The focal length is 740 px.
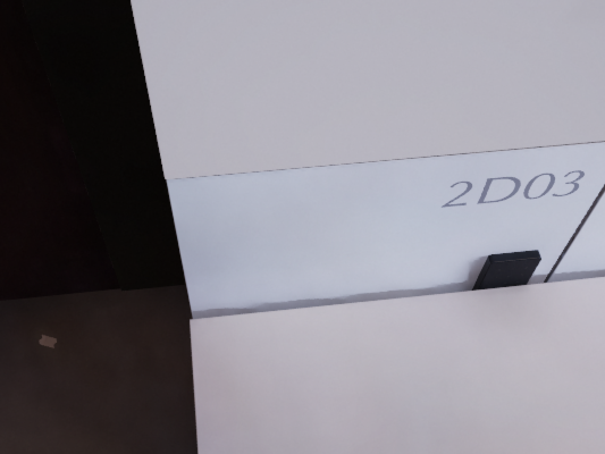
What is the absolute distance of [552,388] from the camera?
0.71m

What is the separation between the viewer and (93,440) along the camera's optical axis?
4.664 feet

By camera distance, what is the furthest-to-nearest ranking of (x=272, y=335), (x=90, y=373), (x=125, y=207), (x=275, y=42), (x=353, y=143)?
(x=90, y=373), (x=125, y=207), (x=272, y=335), (x=353, y=143), (x=275, y=42)

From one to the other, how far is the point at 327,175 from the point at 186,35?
0.597ft

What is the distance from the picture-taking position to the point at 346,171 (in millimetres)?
588

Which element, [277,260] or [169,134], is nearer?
[169,134]

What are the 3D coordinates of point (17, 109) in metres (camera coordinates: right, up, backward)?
(-0.433, 0.178, -1.118)

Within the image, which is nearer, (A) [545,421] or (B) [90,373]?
(A) [545,421]

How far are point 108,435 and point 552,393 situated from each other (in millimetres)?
978

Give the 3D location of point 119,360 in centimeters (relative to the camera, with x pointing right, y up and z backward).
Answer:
(-37.5, -27.4, -151.5)

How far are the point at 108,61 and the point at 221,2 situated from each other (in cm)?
67.6

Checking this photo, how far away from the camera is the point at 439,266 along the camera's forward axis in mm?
740

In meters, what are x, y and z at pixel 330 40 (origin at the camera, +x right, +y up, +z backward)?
(0.018, 0.118, -0.469)

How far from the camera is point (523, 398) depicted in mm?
703

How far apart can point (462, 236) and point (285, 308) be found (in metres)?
0.20

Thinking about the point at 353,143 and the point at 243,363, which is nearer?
the point at 353,143

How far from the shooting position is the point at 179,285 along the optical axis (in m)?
1.62

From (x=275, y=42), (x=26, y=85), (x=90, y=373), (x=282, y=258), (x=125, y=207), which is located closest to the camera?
(x=275, y=42)

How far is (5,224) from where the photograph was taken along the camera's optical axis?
135.2cm

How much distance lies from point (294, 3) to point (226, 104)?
0.09m

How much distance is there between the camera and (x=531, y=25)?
0.48 m

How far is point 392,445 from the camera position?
674 millimetres

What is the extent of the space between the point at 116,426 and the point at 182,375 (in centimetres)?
16.0
